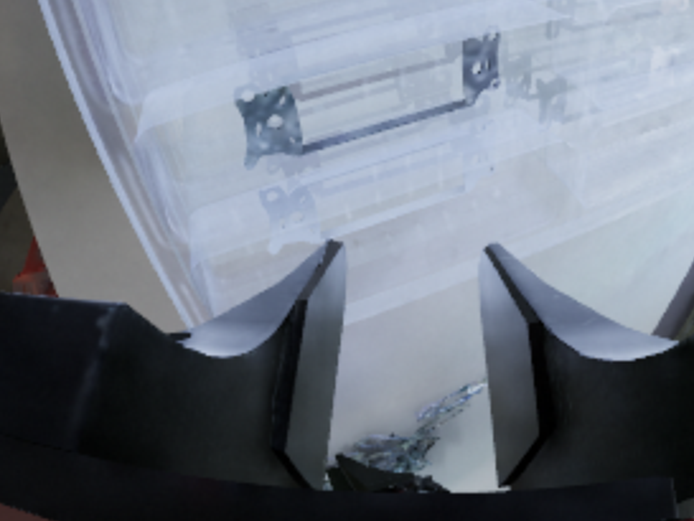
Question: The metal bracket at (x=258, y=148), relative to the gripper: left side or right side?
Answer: Left, judging by the image.

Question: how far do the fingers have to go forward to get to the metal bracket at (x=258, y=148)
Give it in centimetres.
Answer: Still 5.0 centimetres.

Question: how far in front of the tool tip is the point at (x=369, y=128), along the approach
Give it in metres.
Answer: Roughly 0.066 metres.

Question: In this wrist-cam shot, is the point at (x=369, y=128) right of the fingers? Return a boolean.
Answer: false

